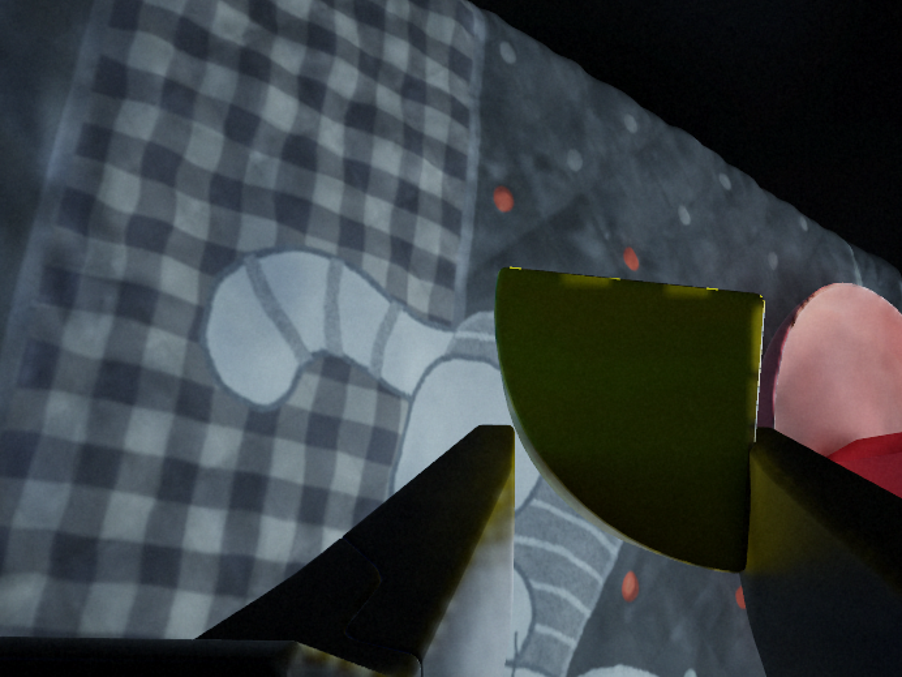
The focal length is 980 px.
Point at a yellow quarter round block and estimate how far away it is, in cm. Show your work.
Position in the image: (652, 390)
Edges: (613, 536), (631, 280)
Size in pixels = √((631 − 613)² + (536 − 280)²) = 257 px
True size ≈ 2.6 cm
Depth = focal length × true size ÷ size in pixels = 980 × 2.6 ÷ 257 = 9.9 cm
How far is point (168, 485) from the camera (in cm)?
24.2
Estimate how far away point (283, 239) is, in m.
0.28
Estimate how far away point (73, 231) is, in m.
0.24
